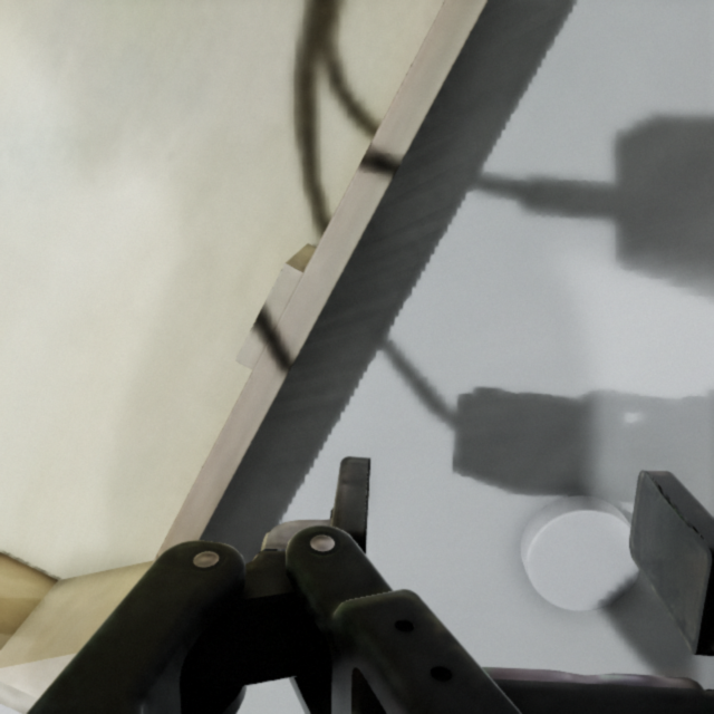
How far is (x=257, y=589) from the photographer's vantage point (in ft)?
0.370

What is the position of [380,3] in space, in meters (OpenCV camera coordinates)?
(0.007, -0.105, 0.208)

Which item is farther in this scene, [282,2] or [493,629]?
[493,629]

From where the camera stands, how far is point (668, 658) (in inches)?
10.47

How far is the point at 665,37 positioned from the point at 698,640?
0.566 feet

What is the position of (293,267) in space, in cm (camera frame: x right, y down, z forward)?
(-1.6, -2.3, 17.9)

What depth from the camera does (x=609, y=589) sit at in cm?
24.7

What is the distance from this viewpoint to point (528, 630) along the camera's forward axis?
0.870 feet

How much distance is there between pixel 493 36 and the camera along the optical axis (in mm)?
212

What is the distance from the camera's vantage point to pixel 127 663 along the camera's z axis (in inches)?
3.46

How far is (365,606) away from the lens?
0.093 m

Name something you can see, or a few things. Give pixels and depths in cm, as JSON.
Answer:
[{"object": "bottle cap", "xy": [567, 553], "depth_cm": 24.4}]

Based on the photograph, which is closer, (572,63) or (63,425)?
(572,63)

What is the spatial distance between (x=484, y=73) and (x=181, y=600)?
0.179 m

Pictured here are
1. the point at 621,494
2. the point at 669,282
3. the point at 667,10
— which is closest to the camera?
the point at 667,10

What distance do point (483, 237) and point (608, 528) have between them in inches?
4.30

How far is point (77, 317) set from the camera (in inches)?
9.31

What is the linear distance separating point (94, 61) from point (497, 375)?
0.537ft
